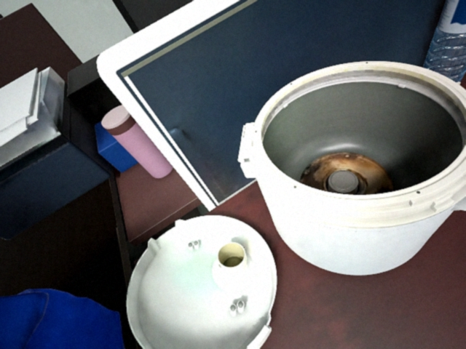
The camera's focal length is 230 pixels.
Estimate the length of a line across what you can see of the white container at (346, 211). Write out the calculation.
Physical size ≈ 24.6 cm
Edge pixels: (352, 62), (352, 274)
Apparent size = 274 − 62 = 212 px
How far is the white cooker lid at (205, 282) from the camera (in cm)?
33.2
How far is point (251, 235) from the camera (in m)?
0.38
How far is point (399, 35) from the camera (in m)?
0.40
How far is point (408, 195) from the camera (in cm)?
16.4
